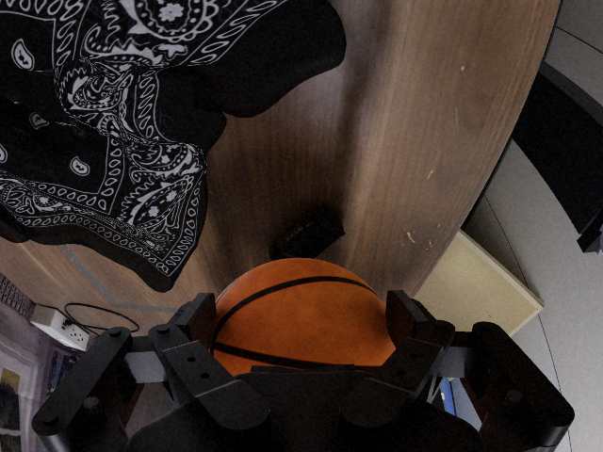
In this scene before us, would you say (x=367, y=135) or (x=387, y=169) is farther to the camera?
(x=387, y=169)

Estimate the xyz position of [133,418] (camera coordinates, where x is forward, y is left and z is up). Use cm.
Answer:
(137.9, 103.3, -118.4)

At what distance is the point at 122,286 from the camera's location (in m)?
0.369

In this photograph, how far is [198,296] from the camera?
0.133 meters

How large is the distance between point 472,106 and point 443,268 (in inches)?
49.77

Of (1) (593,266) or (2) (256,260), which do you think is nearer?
(2) (256,260)

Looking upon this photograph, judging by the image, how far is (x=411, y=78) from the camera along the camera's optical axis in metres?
0.165

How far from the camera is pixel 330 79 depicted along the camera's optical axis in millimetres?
168

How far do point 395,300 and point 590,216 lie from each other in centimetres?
38.5

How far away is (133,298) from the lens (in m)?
0.396

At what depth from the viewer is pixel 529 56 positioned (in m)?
0.141

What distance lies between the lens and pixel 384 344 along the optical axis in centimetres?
13.2

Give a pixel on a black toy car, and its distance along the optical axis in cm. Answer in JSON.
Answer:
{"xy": [311, 234], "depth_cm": 25.1}

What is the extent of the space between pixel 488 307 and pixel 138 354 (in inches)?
54.74

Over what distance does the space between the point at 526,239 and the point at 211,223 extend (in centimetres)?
127.4

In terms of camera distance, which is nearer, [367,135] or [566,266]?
[367,135]

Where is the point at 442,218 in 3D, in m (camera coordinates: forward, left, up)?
(0.268, -0.136, 0.007)

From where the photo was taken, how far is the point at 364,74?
165 millimetres
